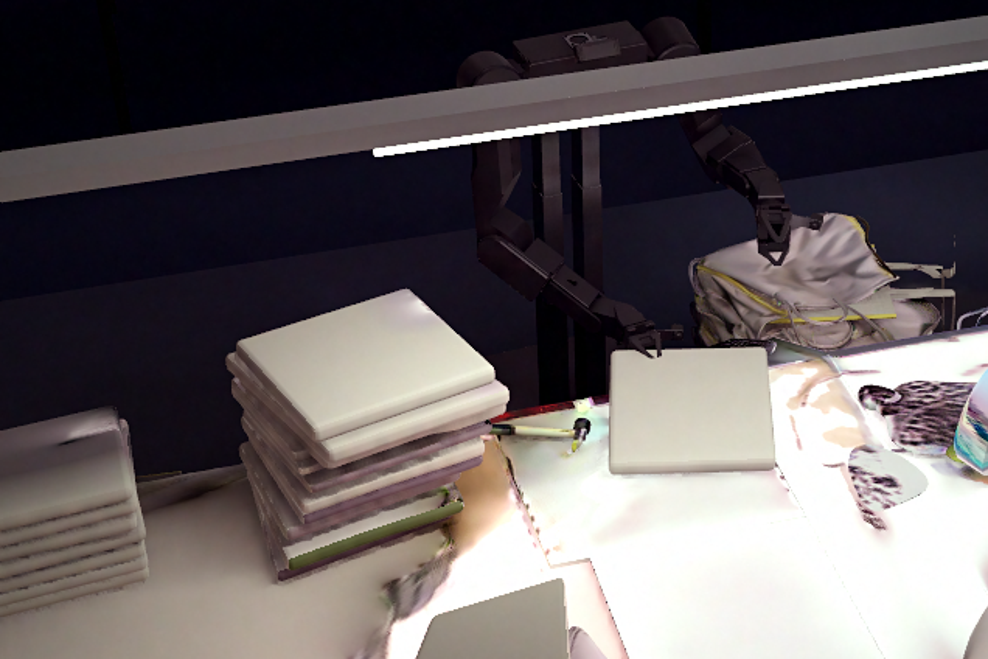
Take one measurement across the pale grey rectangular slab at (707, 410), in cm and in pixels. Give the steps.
Actual size ≈ 32.8 cm
Opposite edges: (609, 412), (771, 409)
Size in the image = √((771 - 609)² + (412 - 409)²) = 162 px
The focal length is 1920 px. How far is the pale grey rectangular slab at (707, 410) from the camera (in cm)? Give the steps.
Distance = focal length × actual size / size in the image = 1920 × 32.8 / 162 = 388.7 cm
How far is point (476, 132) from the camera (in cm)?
292.4
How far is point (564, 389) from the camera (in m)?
4.57
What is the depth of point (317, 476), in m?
3.50
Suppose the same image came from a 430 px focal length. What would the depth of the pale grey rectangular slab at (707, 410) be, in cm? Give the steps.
Distance = focal length × actual size / size in the image = 430 × 32.8 / 162 = 87.1 cm
